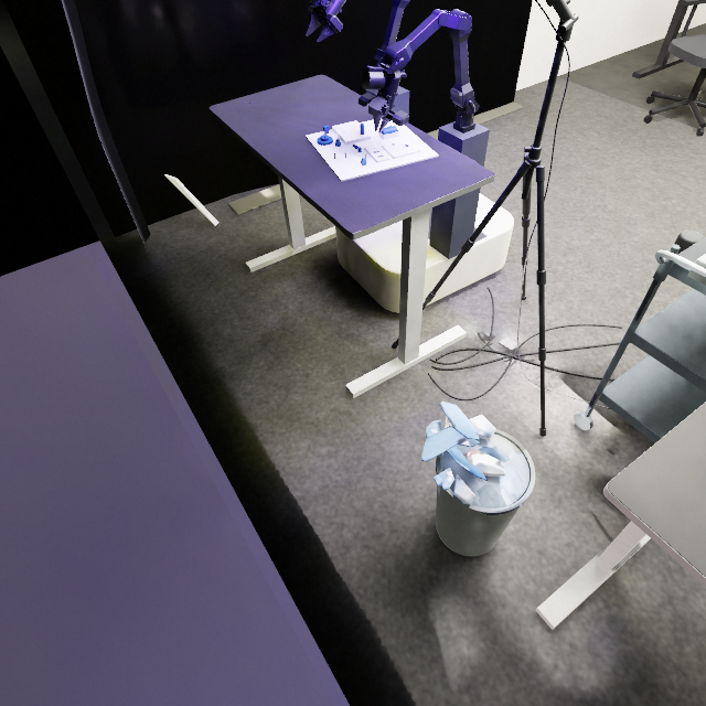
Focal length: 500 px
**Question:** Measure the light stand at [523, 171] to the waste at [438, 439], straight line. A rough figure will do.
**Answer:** Approximately 3 ft

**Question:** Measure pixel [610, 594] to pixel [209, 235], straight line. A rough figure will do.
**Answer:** Approximately 9 ft

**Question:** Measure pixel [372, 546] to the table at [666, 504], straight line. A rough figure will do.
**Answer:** Approximately 3 ft

